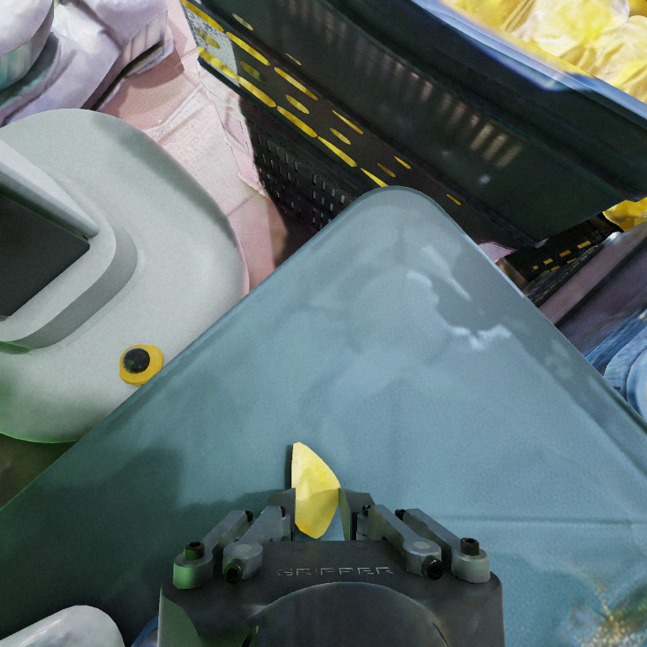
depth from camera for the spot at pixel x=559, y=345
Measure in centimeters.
24.6cm
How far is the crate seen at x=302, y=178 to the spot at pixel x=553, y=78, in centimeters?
50.5cm
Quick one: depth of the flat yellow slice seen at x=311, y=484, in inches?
8.5in
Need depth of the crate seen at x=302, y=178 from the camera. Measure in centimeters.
71.0cm
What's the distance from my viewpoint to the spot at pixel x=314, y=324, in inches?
9.4in
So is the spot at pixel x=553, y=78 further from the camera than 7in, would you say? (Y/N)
Y
